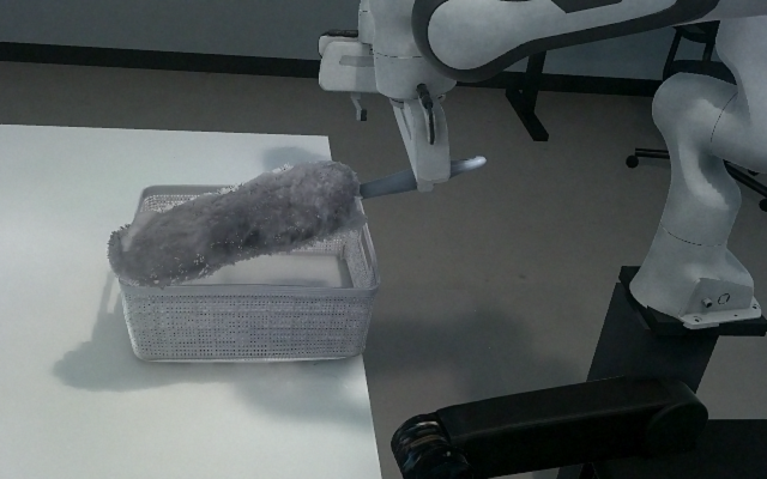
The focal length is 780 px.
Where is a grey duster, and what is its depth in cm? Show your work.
Position in the image: (234, 217)
Opposite edges: (248, 181), (272, 252)
Size in pixels = sqrt((272 - 248)**2 + (252 - 181)**2) = 75 px
Actual size ~ 8.7 cm
Depth = focal length * actual size / size in pixels = 780 * 8.7 / 75 = 90.5 cm
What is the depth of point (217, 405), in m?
0.99
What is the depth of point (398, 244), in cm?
280.7
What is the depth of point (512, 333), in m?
2.42
